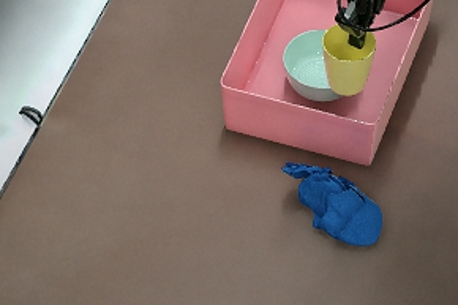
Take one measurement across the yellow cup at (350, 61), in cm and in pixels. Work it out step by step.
Physical span ≈ 6.9 cm
Edges: (323, 56), (370, 66)
Apparent span = √((370 - 323)² + (66 - 56)²) = 48 px
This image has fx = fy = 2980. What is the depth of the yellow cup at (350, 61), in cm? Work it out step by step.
Depth = focal length · physical span / apparent span = 2980 · 6.9 / 48 = 428.4 cm
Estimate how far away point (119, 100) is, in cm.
444.8
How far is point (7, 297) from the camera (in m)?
4.203
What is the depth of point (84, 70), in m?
4.486
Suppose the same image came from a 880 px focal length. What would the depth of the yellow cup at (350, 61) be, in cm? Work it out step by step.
Depth = focal length · physical span / apparent span = 880 · 6.9 / 48 = 126.5 cm
